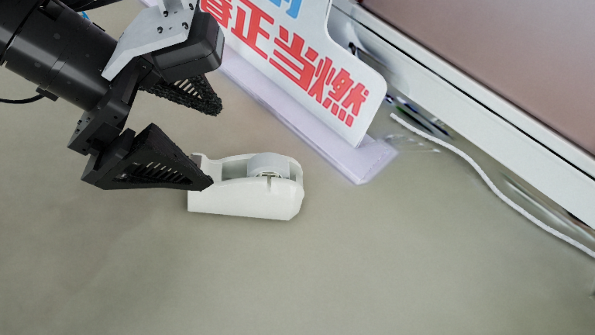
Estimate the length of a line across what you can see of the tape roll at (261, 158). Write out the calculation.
True span ≈ 4.2 cm
Edge pixels: (247, 164), (288, 165)
Span in pixels = √((288 − 247)² + (165 − 164)²) = 41 px
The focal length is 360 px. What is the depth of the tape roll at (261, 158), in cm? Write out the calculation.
Depth = focal length × true span ÷ span in pixels = 360 × 4.2 ÷ 41 = 36.9 cm
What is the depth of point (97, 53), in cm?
24.1
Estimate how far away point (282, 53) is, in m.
0.47
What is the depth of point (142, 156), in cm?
23.6
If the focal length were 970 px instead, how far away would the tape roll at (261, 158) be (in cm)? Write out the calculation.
Depth = focal length × true span ÷ span in pixels = 970 × 4.2 ÷ 41 = 99.4 cm
